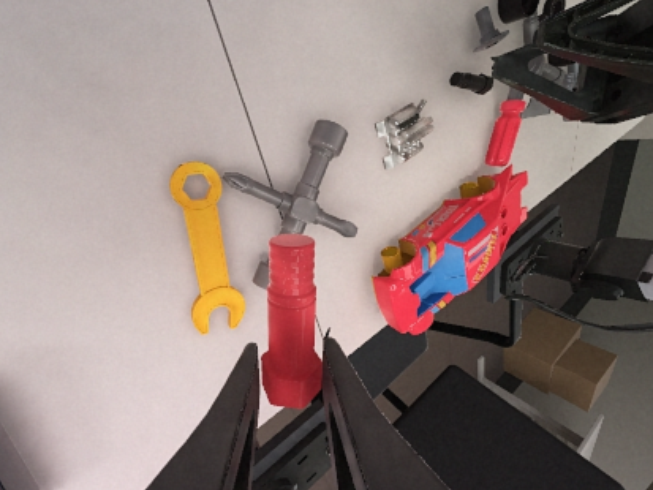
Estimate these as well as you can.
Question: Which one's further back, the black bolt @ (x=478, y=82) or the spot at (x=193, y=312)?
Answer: black bolt @ (x=478, y=82)

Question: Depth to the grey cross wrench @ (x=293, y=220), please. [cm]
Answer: 22.3

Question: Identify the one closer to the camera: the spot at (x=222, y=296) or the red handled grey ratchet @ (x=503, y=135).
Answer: spot at (x=222, y=296)

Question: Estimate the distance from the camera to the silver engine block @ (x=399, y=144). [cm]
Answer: 28.0

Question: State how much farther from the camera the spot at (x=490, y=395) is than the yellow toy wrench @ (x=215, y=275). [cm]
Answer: 67.7

